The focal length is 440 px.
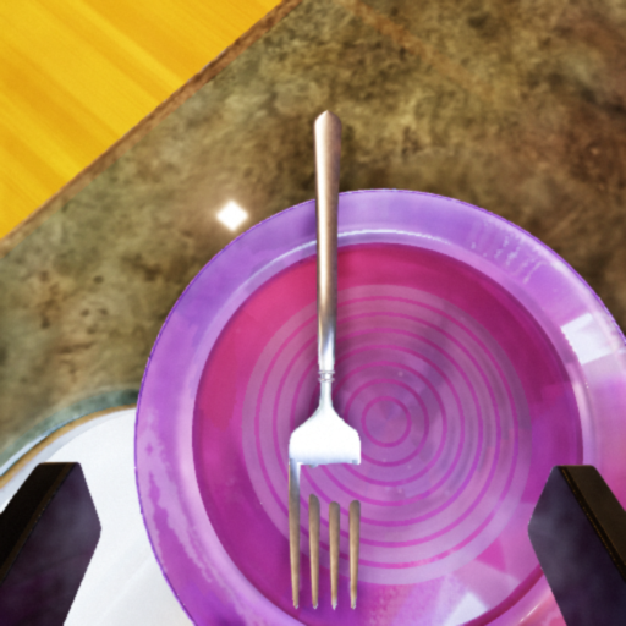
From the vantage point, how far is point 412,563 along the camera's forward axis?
162mm

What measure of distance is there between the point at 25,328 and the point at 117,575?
0.252 meters

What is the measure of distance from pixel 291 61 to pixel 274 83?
0.016 metres

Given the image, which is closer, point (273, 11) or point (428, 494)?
point (428, 494)

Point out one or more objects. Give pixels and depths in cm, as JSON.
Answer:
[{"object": "silver fork", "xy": [327, 441], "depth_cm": 17.1}]

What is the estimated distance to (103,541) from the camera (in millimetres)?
278

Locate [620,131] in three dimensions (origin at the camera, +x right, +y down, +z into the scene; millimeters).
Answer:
(150, -89, 215)

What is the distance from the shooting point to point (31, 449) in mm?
180

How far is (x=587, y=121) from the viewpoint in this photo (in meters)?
0.217

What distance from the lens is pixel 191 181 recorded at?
0.210m

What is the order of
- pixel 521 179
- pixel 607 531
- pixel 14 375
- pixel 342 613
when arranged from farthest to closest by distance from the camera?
1. pixel 521 179
2. pixel 14 375
3. pixel 342 613
4. pixel 607 531

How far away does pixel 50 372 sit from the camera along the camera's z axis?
0.612 feet

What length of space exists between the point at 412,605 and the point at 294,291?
127mm

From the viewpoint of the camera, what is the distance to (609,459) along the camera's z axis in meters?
0.166

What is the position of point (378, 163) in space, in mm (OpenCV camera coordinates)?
(31, -72, 212)

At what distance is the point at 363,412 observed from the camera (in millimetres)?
175

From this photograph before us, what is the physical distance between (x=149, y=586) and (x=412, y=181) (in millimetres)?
362

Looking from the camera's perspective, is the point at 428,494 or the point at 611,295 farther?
the point at 611,295
